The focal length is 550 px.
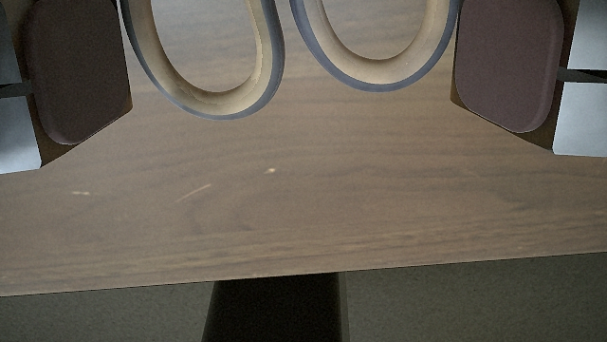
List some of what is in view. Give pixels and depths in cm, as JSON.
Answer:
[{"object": "scissors", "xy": [267, 43], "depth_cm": 13.8}]

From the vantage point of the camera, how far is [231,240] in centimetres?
27.5

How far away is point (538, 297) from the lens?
4.819ft

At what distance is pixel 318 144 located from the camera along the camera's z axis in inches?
9.67

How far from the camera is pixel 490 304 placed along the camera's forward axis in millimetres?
1485

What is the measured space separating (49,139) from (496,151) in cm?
19.2

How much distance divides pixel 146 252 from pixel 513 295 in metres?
1.380

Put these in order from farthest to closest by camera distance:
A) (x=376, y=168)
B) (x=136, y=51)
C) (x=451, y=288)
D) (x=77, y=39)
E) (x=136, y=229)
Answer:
1. (x=451, y=288)
2. (x=136, y=229)
3. (x=376, y=168)
4. (x=136, y=51)
5. (x=77, y=39)

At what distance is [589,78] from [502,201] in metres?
0.160

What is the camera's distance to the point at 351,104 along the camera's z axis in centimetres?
23.5

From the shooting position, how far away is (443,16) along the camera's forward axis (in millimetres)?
138

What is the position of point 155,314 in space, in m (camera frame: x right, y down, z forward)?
(-0.412, 0.399, 1.527)

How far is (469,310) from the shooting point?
4.912ft

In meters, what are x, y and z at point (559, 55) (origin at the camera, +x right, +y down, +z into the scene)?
(0.049, -0.022, 0.106)

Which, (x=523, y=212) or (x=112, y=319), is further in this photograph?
(x=112, y=319)

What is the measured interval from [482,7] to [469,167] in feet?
0.451

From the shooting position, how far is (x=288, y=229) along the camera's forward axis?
0.888ft

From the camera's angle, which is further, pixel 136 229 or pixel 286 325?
pixel 286 325
